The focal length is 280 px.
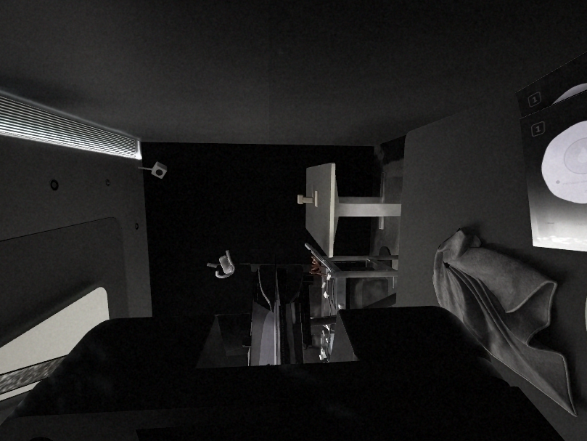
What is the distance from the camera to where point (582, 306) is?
316 mm

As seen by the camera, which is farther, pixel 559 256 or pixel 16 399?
pixel 16 399

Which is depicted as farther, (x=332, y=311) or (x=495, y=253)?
(x=332, y=311)

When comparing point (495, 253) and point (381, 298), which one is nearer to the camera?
point (495, 253)

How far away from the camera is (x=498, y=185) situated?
17.04 inches

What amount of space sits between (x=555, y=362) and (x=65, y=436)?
1.587ft

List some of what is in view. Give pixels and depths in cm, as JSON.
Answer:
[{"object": "grey cloth", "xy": [517, 309], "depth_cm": 37.3}]

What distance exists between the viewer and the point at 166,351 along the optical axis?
3.9 centimetres

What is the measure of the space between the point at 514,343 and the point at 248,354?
370 millimetres

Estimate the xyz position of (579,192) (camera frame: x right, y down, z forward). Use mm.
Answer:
(305, -29, 297)

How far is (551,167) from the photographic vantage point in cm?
32.4

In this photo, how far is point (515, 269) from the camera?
380mm

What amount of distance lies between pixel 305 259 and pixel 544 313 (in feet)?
1.028

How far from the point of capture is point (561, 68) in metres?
0.319

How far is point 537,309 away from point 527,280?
4.1cm

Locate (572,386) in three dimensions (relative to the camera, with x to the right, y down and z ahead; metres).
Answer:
(0.328, 0.195, 0.326)

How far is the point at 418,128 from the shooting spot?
66.5 centimetres

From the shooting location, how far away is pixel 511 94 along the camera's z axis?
409mm
